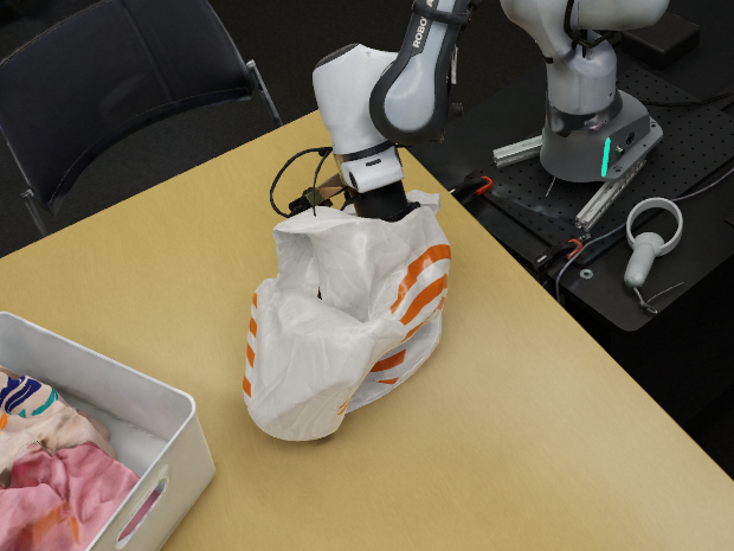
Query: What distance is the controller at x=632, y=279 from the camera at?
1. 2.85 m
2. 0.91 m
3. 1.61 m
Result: 3
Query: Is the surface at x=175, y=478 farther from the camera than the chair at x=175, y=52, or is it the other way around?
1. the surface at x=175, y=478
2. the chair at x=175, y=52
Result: 2
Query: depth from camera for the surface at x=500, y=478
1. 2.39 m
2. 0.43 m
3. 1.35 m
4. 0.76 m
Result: 3
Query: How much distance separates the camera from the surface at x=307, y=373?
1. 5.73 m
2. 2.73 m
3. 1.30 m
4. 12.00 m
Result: 3
